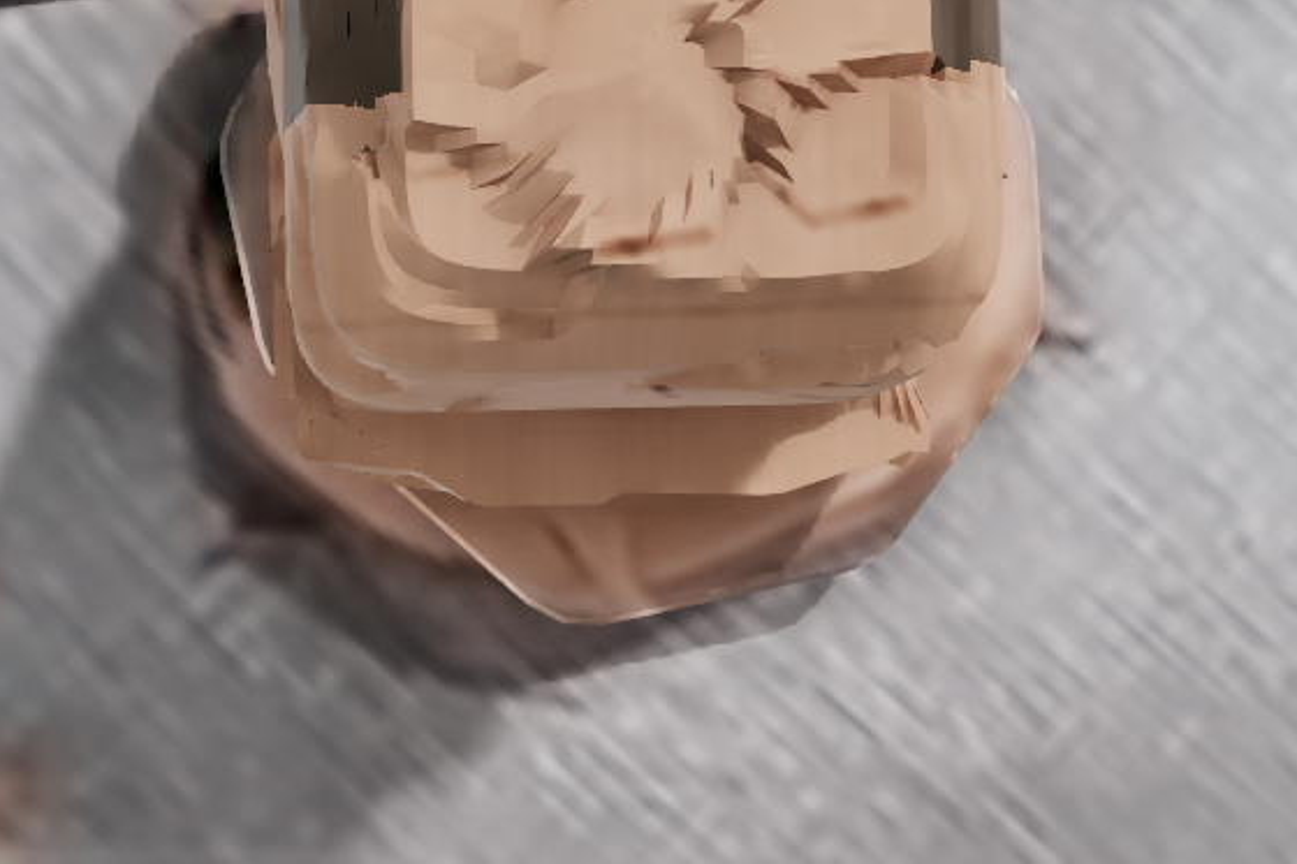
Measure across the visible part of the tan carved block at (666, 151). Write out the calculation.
Real size: about 6.3 cm
Edge pixels: (268, 163), (1007, 141)
Size in pixels = sqrt((1007 - 268)^2 + (163 - 141)^2) = 739 px
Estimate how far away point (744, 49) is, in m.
0.154
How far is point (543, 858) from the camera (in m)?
0.249
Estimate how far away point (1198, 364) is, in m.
0.252
